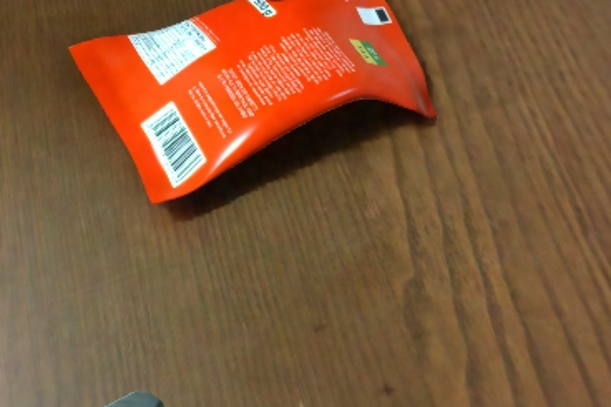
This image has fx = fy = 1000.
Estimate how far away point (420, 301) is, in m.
0.424
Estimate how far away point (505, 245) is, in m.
0.440
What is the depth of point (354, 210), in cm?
45.4
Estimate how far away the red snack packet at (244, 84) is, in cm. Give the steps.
Physical size ≈ 15.4 cm
Opposite edges: (118, 132), (399, 26)
Size in the image = sqrt((399 - 118)^2 + (132 - 26)^2) = 300 px
Depth = focal length * physical size / size in the image = 1000 * 15.4 / 300 = 51.3 cm
